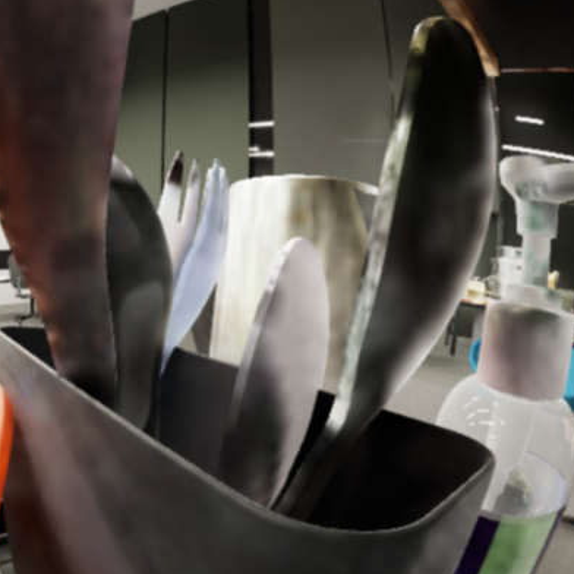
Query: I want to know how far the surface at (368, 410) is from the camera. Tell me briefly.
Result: Around 7.4 cm.
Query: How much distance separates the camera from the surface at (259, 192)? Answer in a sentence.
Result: The depth is 27.3 cm.
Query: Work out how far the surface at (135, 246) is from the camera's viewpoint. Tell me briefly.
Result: Somewhere near 8.3 cm.
